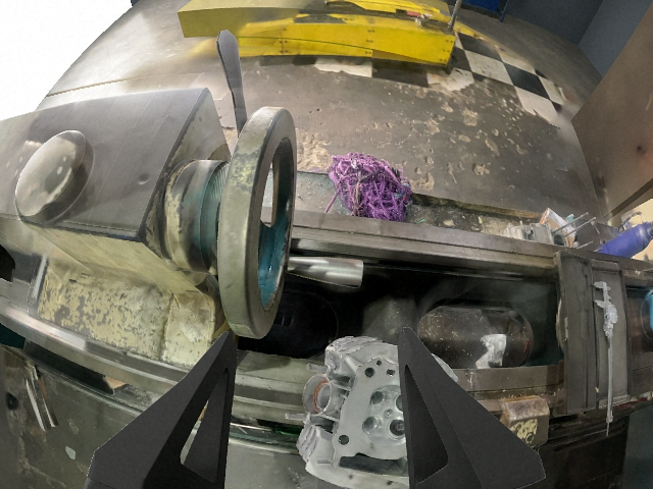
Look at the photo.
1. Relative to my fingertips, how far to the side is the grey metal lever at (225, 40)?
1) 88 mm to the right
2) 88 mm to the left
2) 88 mm to the left
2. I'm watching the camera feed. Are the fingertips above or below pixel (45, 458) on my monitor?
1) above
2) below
1) above
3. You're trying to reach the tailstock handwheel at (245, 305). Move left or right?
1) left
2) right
1) left
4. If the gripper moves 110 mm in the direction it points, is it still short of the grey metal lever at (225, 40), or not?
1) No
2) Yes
2) Yes
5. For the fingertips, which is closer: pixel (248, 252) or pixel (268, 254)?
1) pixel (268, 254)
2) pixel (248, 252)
2) pixel (248, 252)
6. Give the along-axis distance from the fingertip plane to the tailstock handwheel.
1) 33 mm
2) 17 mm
1) 33 mm
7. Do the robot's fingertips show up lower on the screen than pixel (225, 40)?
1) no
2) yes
2) yes
